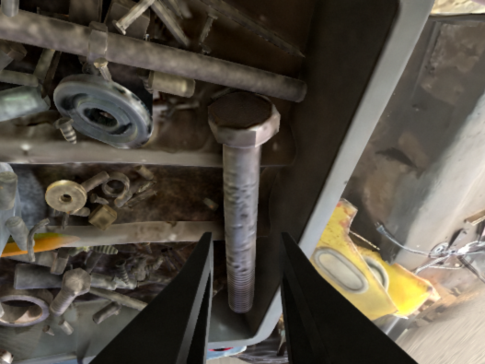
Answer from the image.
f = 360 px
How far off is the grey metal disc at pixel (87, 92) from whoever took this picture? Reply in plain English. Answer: The scene depth at the grey metal disc at pixel (87, 92) is 115 mm.
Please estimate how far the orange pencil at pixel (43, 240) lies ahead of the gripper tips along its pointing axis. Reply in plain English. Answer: The fingertips would come level with the orange pencil at pixel (43, 240) after a forward move of 7 mm.
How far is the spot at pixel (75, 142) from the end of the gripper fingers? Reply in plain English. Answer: The spot at pixel (75, 142) sits 76 mm from the gripper's fingertips.
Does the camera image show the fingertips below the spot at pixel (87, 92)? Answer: Yes.
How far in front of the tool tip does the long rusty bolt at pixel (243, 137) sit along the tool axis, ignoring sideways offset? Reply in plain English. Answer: Only counting the approach direction, the long rusty bolt is forward of the fingertip plane by 8 mm.
